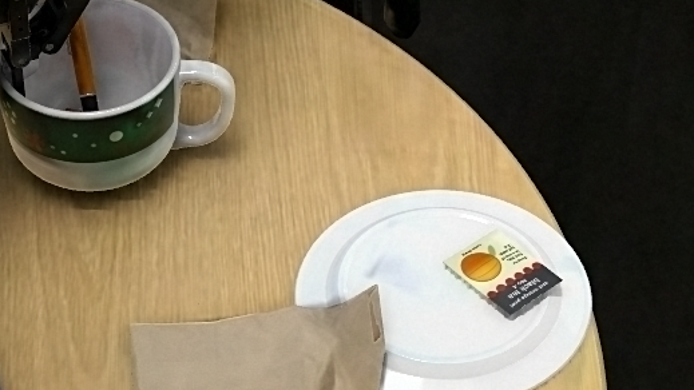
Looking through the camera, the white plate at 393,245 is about 164 centimeters away.
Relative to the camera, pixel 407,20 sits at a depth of 200 centimeters.
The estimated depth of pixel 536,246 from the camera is 165 centimeters.
